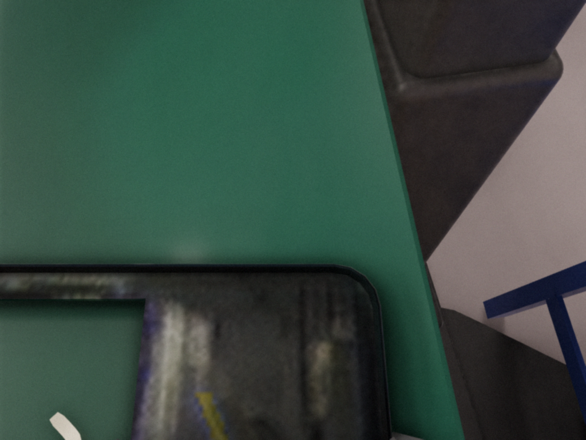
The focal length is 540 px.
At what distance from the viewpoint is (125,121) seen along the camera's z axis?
0.160 metres

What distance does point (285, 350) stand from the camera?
0.406 ft

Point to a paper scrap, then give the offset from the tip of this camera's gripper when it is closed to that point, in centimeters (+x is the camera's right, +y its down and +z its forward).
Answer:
[61,419], offset (-4.5, -0.7, 0.5)

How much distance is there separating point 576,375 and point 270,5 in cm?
69.9

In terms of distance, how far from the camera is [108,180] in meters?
0.151

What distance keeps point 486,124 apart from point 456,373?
548mm

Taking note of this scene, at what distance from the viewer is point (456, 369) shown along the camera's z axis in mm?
822

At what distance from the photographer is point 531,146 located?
106.4cm

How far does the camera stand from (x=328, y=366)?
0.403ft

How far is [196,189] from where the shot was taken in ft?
0.494

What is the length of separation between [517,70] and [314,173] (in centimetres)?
24.2

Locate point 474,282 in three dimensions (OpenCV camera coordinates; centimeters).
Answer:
(31.7, 10.9, 93.8)

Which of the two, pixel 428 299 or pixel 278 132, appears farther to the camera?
pixel 278 132

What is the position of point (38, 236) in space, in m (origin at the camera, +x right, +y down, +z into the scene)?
(-0.068, 0.004, 0.143)

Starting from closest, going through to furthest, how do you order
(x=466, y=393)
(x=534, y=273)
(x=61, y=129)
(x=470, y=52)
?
(x=61, y=129) → (x=470, y=52) → (x=466, y=393) → (x=534, y=273)

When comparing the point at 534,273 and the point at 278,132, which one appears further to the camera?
the point at 534,273

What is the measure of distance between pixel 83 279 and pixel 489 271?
914 millimetres

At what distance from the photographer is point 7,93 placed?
0.533ft
